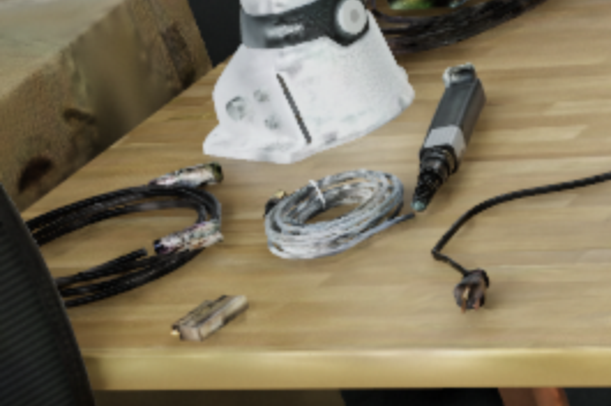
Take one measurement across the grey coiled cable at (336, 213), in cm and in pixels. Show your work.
Physical size ≈ 13.1 cm
Edges: (266, 235), (403, 193)
Apparent size = √((403 − 266)² + (235 − 193)²) = 143 px
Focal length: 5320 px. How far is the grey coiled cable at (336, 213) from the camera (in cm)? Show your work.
Depth = focal length × physical size / apparent size = 5320 × 13.1 / 143 = 487.4 cm
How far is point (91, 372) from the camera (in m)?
4.834
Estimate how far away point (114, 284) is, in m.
4.948
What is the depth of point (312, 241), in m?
4.862
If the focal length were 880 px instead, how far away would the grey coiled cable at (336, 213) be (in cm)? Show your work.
Depth = focal length × physical size / apparent size = 880 × 13.1 / 143 = 80.6 cm
